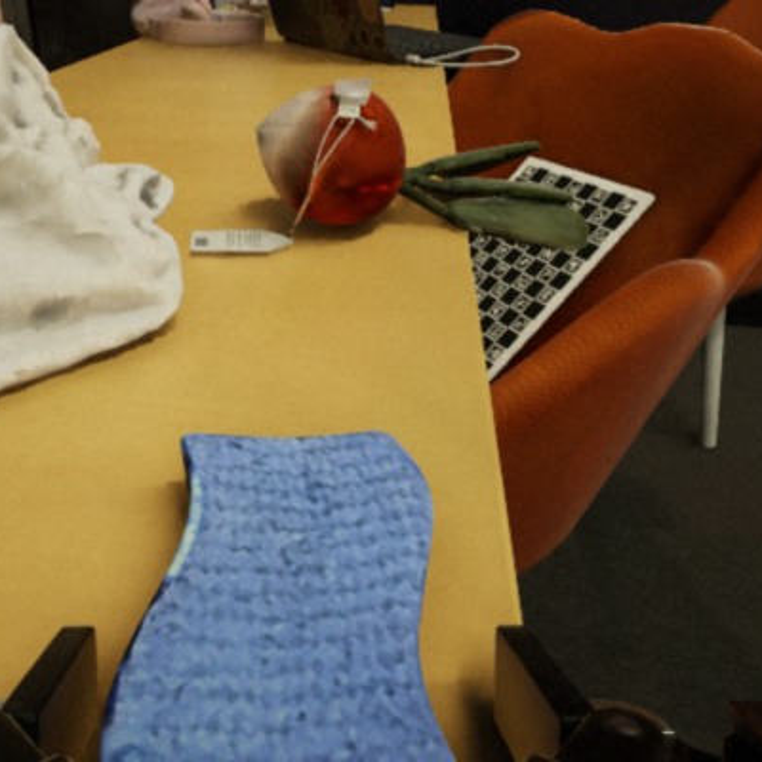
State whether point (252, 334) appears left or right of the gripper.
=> Left
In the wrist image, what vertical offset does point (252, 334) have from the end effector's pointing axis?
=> Up 6.9 cm
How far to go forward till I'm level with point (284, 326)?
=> 14.8 cm
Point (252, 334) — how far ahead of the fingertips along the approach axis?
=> 14.1 cm
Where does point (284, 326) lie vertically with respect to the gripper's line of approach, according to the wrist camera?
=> Up 7.2 cm
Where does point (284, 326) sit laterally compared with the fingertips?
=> Left 0.5 cm
